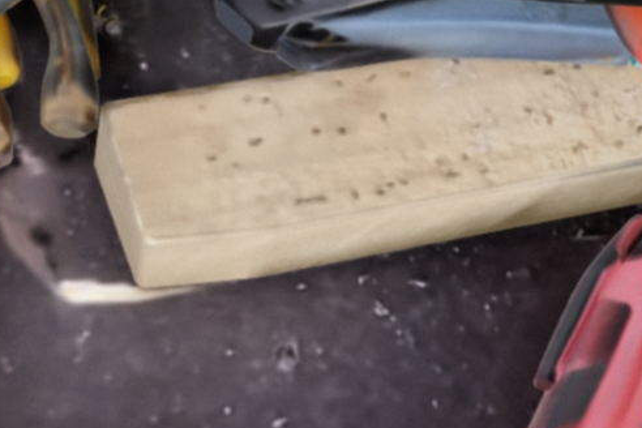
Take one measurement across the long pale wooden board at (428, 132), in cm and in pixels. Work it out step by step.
Actual size ≈ 6.8 cm
Endpoints: (416, 60), (446, 241)
Size in the image = √((446 − 416)² + (241 − 60)²) = 183 px
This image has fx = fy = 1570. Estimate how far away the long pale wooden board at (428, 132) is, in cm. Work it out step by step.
Depth = focal length × actual size ÷ size in the image = 1570 × 6.8 ÷ 183 = 58.3 cm
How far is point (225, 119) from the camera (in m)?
0.553
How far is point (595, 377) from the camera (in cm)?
50.1
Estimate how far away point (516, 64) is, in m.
0.571
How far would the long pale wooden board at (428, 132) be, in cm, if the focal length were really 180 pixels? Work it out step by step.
Depth = focal length × actual size ÷ size in the image = 180 × 6.8 ÷ 183 = 6.7 cm
